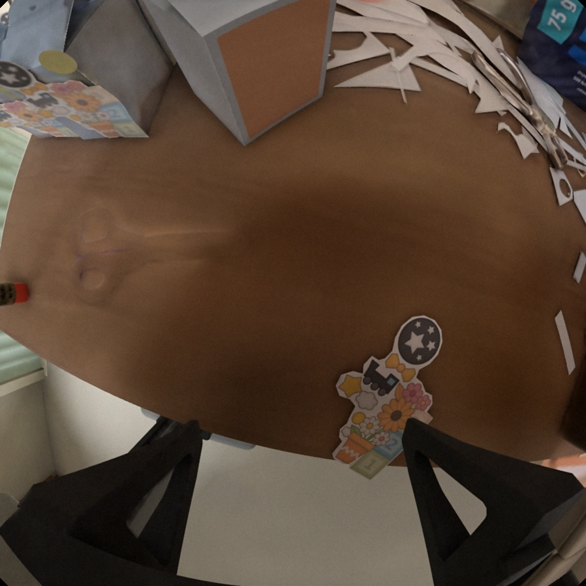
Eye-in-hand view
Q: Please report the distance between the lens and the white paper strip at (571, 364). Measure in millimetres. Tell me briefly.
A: About 157 millimetres.
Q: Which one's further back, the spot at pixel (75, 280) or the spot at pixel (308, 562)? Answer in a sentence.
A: The spot at pixel (308, 562) sits farther back.
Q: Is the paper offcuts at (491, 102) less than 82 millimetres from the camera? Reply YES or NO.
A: NO
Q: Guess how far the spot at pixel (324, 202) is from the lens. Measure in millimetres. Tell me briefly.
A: 155 millimetres.
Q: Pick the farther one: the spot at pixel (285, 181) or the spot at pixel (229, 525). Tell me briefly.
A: The spot at pixel (229, 525).
